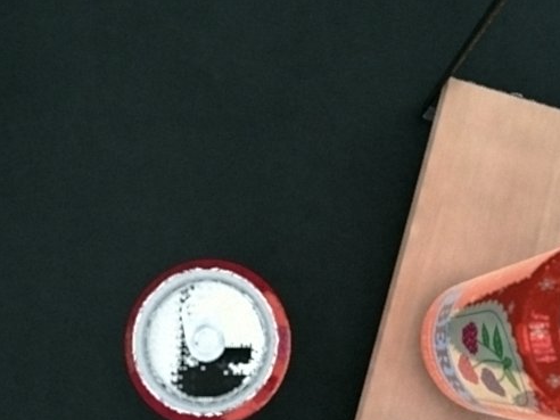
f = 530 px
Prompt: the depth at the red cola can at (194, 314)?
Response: 19.8 cm

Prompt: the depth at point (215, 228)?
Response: 33.0 cm

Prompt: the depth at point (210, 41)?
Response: 36.7 cm

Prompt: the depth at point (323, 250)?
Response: 33.1 cm

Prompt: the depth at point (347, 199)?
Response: 34.1 cm

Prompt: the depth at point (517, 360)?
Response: 17.7 cm

